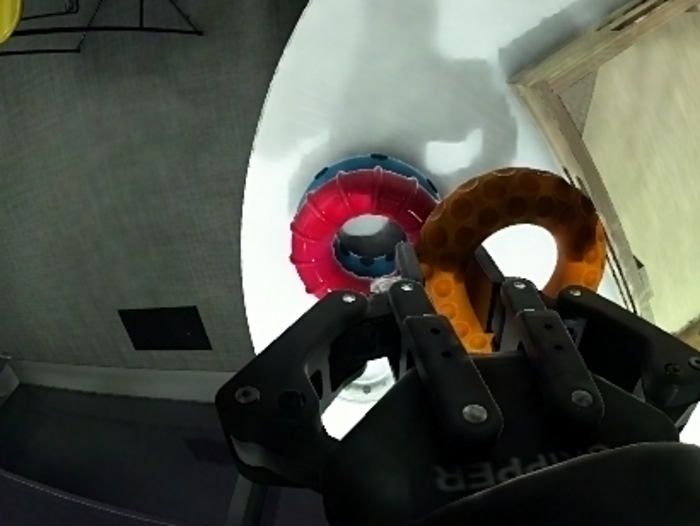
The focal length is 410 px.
**Looking at this photo, what's the depth of pixel 407,12 (cm)? Return JSON.**
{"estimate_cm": 21.0}

**How far away does pixel 523,362 sit from the point where this was shot (cm)? Return JSON.**
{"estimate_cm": 9.5}

**What's the z-distance of pixel 373,499 from the camera (cm)? Return JSON.**
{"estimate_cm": 6.3}

**Roughly how much farther back than pixel 318,463 is pixel 531,267 (cm)? Return JSON.**
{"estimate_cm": 20.6}

**What's the distance to pixel 323,482 from the camera position (cm)? Return JSON.**
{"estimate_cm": 7.1}

**What is the depth value of pixel 373,140 (cm)? Return JSON.**
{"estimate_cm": 25.0}

**Taking depth into account, what's the distance between pixel 323,482 and pixel 373,140 (cm)? Return JSON.**
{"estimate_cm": 21.6}

